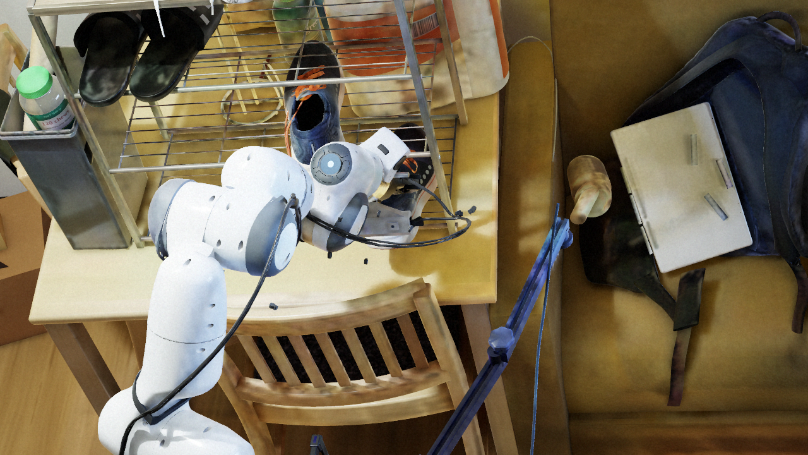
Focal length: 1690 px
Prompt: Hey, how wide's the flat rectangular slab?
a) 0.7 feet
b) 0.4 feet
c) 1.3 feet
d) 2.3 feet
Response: a)

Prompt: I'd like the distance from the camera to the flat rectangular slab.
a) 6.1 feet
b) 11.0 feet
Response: b)

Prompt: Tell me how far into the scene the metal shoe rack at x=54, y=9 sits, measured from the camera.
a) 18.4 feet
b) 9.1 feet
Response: b)

